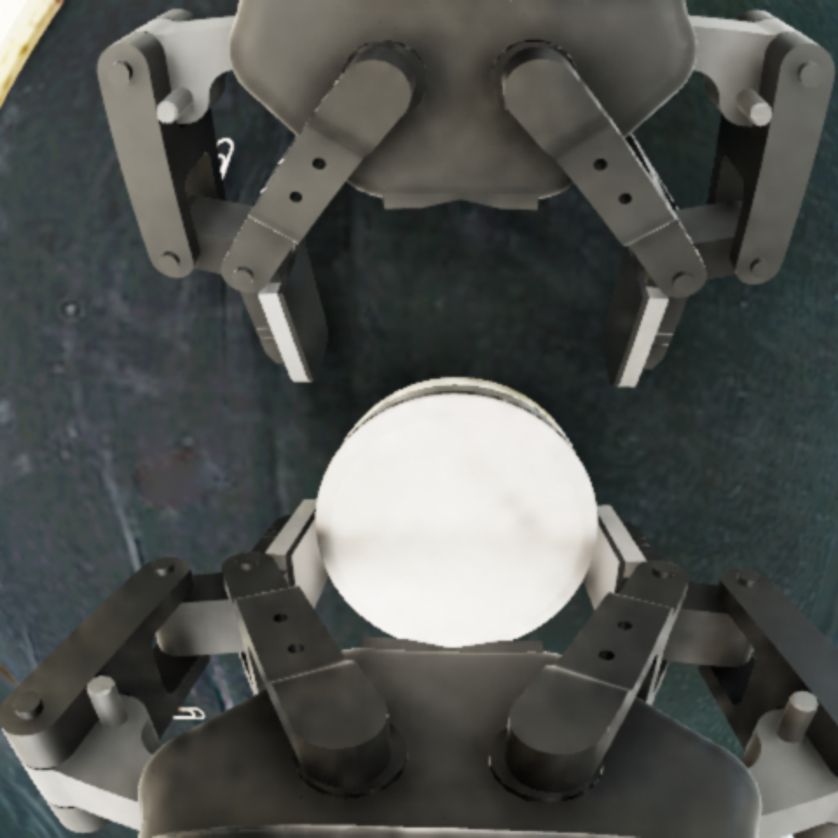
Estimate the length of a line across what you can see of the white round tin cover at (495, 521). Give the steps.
Physical size: about 7.1 cm
Opposite edges: (316, 521), (596, 521)
Size in pixels = 596 - 316 = 280 px
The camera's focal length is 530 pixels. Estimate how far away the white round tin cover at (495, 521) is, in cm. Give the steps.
Distance = focal length * physical size / size in pixels = 530 * 7.1 / 280 = 13.4 cm
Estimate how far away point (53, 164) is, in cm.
15.3
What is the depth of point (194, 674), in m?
0.10
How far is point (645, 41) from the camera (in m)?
0.07
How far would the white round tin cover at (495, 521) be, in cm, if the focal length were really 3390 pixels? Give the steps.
Distance = focal length * physical size / size in pixels = 3390 * 7.1 / 280 = 86.0 cm
